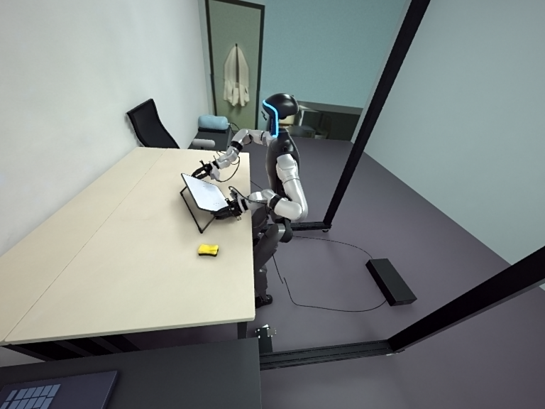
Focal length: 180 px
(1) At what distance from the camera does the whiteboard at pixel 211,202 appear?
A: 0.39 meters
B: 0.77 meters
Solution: B: 0.77 meters
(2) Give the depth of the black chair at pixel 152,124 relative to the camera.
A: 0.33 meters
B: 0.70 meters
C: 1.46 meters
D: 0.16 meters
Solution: C: 1.46 meters
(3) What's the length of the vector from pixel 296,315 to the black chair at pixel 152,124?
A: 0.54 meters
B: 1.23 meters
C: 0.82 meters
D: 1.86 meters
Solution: D: 1.86 meters
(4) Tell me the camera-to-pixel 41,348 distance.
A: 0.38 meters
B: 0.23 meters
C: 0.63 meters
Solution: C: 0.63 meters
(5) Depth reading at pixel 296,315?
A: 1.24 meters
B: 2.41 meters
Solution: A: 1.24 meters
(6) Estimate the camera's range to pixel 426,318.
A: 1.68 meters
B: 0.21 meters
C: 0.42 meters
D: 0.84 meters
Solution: D: 0.84 meters
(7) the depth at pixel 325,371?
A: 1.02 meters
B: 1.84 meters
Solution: A: 1.02 meters
